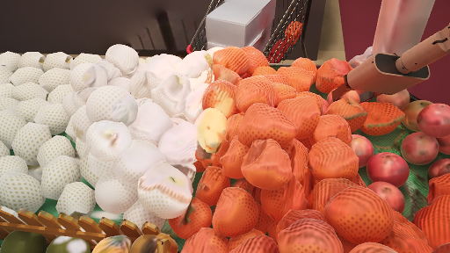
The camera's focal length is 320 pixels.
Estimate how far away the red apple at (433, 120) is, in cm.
74.7
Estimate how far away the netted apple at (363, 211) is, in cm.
49.2
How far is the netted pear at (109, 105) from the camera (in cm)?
61.5
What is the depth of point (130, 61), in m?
0.98
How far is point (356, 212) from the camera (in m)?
0.48
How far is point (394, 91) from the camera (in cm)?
78.9
